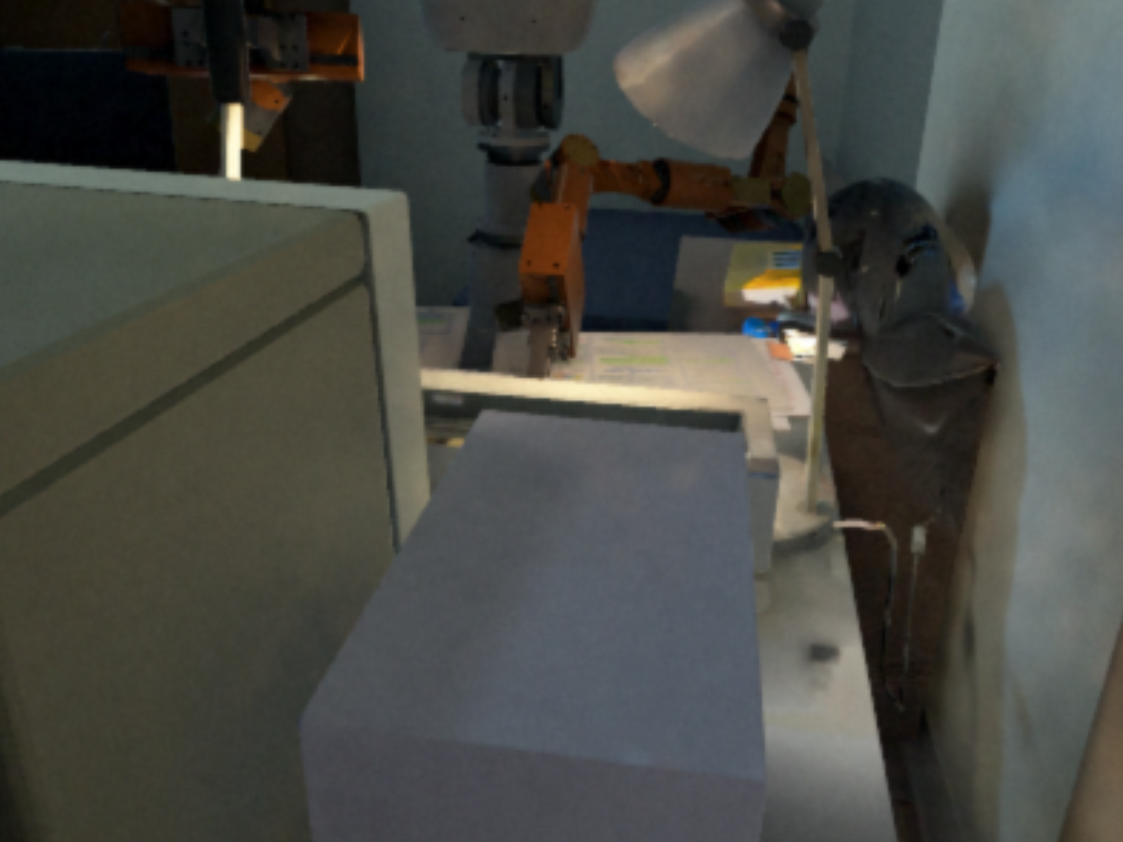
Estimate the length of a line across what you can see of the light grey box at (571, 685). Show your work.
True size ≈ 14.4 cm
Opposite edges: (317, 685), (762, 685)
Apparent size = 762 - 317 = 445 px
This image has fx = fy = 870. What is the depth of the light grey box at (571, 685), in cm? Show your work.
Distance = focal length · true size / apparent size = 870 · 14.4 / 445 = 28.2 cm
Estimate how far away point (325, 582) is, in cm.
38.2
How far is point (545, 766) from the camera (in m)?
0.258
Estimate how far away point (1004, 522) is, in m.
1.212
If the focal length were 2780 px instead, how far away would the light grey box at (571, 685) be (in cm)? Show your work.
Distance = focal length · true size / apparent size = 2780 · 14.4 / 445 = 90.0 cm
